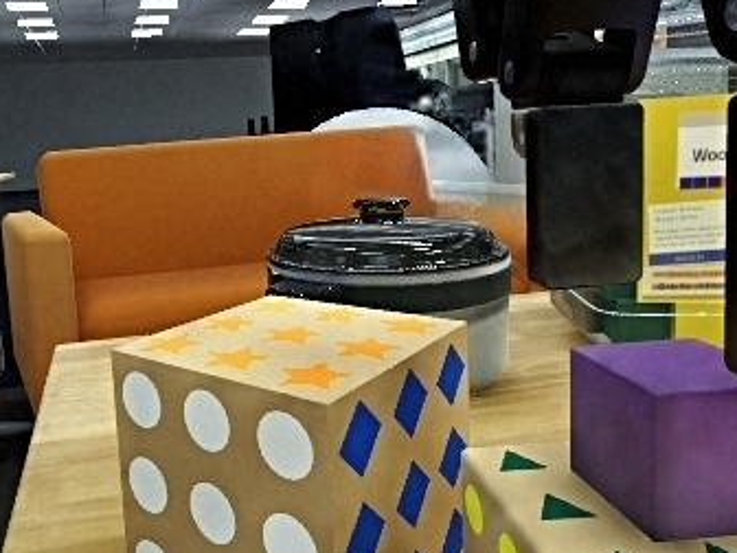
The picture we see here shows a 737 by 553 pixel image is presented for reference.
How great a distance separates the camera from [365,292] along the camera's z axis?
0.307 m

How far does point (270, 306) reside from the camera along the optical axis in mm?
215

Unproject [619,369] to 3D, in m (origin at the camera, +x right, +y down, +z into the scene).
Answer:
(0.042, 0.015, 0.130)

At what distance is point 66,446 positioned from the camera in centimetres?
27.1

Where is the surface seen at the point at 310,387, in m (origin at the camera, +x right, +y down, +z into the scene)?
(-0.014, 0.023, 0.147)

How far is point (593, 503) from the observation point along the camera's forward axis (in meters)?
0.137

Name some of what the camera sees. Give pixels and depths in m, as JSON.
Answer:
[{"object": "big wooden puzzle cube", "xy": [354, 514], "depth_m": 0.151}, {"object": "purple block", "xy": [663, 411], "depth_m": 0.121}, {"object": "transparent pot lid", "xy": [310, 244], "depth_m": 0.324}]

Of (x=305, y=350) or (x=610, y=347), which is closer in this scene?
(x=610, y=347)

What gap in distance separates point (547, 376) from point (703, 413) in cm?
24.1

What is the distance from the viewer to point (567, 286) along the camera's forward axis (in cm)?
15.0

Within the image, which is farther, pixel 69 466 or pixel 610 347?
pixel 69 466

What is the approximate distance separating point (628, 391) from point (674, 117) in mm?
272

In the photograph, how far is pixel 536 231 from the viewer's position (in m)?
0.149

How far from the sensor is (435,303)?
31.1cm

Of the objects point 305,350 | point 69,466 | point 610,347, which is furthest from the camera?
point 69,466

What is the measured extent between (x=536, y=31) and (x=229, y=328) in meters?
0.110

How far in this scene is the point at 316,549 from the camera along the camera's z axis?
0.148 meters
